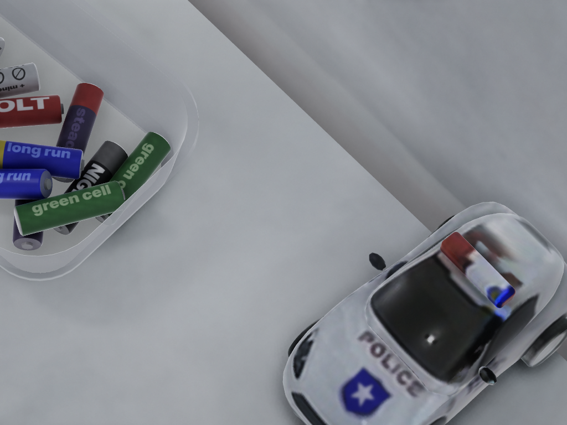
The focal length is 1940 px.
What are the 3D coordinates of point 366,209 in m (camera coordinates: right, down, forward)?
(0.040, -0.001, 0.922)

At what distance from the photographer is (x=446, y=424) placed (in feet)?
2.86

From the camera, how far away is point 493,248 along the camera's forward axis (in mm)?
844

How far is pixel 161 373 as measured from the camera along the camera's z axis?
2.865ft

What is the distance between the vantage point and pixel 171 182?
0.92 m

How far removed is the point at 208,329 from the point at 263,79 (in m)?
0.14

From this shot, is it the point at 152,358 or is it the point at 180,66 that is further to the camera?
the point at 180,66

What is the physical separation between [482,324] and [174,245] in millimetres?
159

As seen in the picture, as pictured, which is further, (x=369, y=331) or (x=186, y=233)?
(x=186, y=233)

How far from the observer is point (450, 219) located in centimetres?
88.3

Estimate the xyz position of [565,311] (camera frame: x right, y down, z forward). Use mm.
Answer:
(127, 45, 871)

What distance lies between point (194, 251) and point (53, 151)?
0.08m

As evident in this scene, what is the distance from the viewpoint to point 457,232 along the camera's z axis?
83.8 centimetres

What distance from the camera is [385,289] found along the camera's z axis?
84.6cm

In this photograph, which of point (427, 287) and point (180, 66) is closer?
point (427, 287)

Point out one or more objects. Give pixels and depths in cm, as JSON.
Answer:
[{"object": "red battery", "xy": [20, 110], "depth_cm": 91.4}, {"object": "green battery", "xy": [30, 224], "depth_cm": 87.3}, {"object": "blue battery", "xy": [42, 179], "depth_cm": 88.0}, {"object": "white toy police car", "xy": [429, 353], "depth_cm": 83.3}]

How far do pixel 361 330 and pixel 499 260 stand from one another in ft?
0.22

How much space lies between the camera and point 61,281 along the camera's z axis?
89.1 cm
